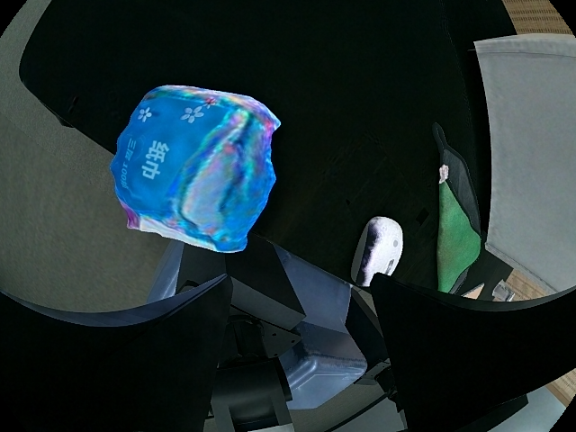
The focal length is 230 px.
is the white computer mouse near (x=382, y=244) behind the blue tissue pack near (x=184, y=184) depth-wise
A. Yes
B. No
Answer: A
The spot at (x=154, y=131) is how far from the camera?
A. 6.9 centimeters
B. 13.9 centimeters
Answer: B
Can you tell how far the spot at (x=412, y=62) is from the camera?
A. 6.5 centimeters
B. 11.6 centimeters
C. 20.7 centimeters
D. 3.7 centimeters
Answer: C
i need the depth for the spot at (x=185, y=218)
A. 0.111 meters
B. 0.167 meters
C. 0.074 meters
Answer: B
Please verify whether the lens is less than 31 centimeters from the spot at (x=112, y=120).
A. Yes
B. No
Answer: A
